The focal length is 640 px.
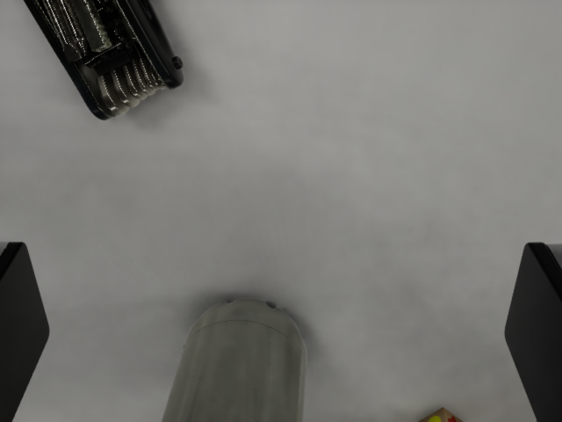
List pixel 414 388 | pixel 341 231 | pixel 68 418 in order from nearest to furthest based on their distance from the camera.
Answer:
pixel 341 231 < pixel 414 388 < pixel 68 418

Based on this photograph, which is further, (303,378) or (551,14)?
(303,378)

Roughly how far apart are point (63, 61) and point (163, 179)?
81mm

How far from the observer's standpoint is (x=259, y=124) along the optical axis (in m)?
0.30

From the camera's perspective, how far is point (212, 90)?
0.30 m

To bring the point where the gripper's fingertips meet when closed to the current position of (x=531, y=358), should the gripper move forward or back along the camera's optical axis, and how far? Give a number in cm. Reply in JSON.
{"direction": "back", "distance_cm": 1.7}

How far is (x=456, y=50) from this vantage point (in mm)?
278

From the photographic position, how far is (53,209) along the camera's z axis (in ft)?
1.11

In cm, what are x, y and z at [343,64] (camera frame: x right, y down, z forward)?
(2.8, -6.5, 28.5)

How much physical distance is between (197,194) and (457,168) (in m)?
0.13

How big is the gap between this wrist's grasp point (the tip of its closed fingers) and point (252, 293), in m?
0.24

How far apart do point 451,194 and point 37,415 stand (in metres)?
0.31

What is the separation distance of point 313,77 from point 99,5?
3.81 inches

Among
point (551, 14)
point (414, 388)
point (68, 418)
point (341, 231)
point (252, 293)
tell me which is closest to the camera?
point (551, 14)

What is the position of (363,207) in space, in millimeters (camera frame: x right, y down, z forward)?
(42, -2, 323)

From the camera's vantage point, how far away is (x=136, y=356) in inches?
15.40

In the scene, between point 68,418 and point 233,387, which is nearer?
point 233,387

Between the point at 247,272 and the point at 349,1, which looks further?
the point at 247,272

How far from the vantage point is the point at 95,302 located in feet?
1.22

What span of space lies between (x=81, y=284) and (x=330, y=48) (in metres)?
0.20

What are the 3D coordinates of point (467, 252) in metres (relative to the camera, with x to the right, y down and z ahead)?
(0.097, 0.022, 0.333)

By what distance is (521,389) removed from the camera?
1.249 ft

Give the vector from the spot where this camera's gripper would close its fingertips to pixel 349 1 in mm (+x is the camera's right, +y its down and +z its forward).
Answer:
(31, -96, 153)

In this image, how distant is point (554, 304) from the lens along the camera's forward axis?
91 millimetres

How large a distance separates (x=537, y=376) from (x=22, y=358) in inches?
3.16

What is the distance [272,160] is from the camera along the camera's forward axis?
1.027 feet

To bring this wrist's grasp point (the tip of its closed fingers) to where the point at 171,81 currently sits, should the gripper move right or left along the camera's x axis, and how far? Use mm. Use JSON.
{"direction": "left", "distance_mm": 44}
